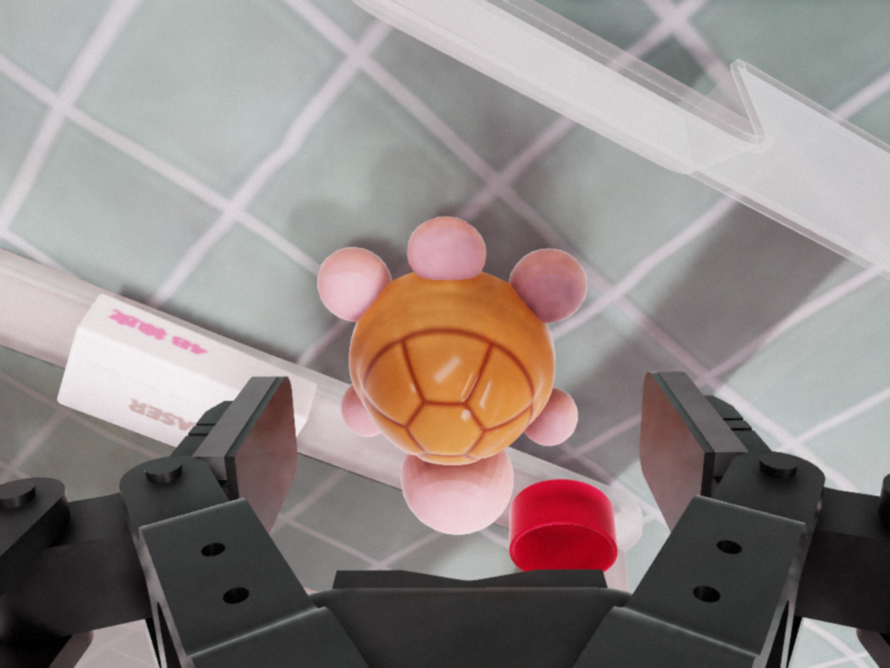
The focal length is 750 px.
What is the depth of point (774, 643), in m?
0.084
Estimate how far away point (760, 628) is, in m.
0.067
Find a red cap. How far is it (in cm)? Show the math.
Position in the image: (584, 511)
Edges: (509, 525), (615, 525)
Size in pixels = 615 - 509 = 106 px
True size ≈ 2.9 cm
Distance = focal length · true size / size in pixels = 750 · 2.9 / 106 = 20.5 cm
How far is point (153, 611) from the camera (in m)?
0.090
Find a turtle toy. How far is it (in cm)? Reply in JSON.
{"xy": [414, 356], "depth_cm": 15.0}
